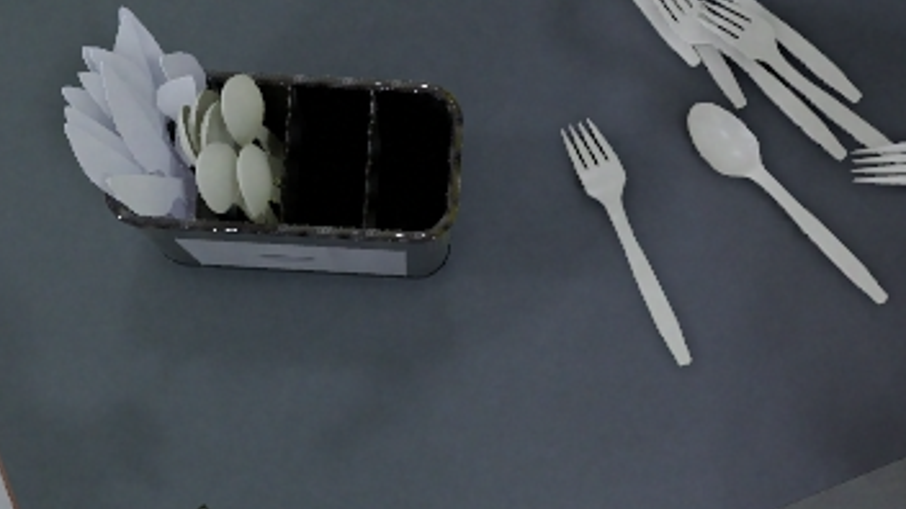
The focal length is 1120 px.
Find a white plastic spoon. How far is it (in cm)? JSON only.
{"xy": [742, 160], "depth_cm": 71.0}
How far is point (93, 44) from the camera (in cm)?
72.7
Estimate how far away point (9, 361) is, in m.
0.705
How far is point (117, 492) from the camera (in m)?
0.695
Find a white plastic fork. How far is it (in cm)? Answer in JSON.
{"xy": [827, 140], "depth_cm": 71.0}
